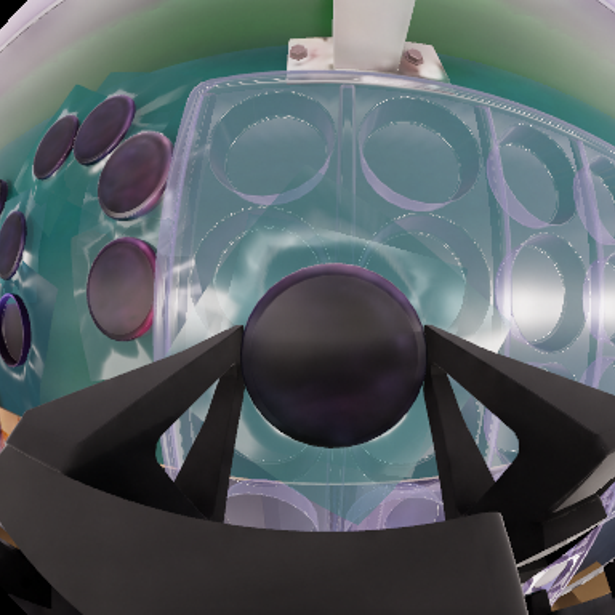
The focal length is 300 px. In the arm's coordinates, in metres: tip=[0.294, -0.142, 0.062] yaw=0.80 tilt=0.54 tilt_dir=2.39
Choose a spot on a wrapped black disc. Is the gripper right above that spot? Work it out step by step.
Wrapped black disc: at (42, 157)
Spot straight below the gripper: (333, 339)
Error right in the picture ≈ -0.250 m
Error up in the picture ≈ 0.140 m
Picture right, in the arm's axes = (cos(yaw), sin(yaw)) = (cos(0.80), sin(0.80)) = (0.697, 0.717)
Picture up, in the arm's axes = (-sin(yaw), cos(yaw)) = (-0.717, 0.697)
Move = error right × picture right + error up × picture up = -0.250 × (0.697, 0.717) + 0.140 × (-0.717, 0.697) = (-0.275, -0.082) m
Goal = tip + move = (0.294, -0.142) + (-0.275, -0.082) = (0.019, -0.224) m
Length of the move = √((-0.275)² + (-0.082)²) = 0.287 m
Lined up (within 0.02 m)? 0.287 ≥ 0.02, so no
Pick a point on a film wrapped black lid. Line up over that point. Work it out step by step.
Film wrapped black lid: at (26, 357)
Spot straight below the gripper: (333, 339)
Error right in the picture ≈ -0.254 m
Error up in the picture ≈ -0.031 m
Picture right, in the arm's axes = (cos(yaw), sin(yaw)) = (cos(0.80), sin(0.80)) = (0.697, 0.717)
Picture up, in the arm's axes = (-sin(yaw), cos(yaw)) = (-0.717, 0.697)
Move = error right × picture right + error up × picture up = -0.254 × (0.697, 0.717) + (-0.031) × (-0.717, 0.697) = (-0.155, -0.204) m
Goal = tip + move = (0.294, -0.142) + (-0.155, -0.204) = (0.139, -0.346) m
Length of the move = √((-0.155)² + (-0.204)²) = 0.256 m
Lined up to begin with (within 0.02 m)? 0.256 ≥ 0.02, so no
